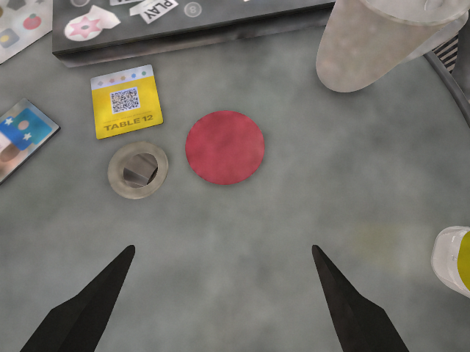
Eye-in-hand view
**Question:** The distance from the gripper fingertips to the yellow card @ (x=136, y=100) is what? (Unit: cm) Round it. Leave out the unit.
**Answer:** 21

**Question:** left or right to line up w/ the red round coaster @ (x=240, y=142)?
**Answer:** right

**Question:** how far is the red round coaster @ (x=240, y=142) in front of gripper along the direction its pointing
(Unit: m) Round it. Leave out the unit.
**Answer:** 0.12

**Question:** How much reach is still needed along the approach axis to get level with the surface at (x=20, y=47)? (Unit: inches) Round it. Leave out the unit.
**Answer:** 9

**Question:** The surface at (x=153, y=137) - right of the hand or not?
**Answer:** no

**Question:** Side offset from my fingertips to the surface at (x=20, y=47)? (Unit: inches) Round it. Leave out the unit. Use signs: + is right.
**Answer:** -11

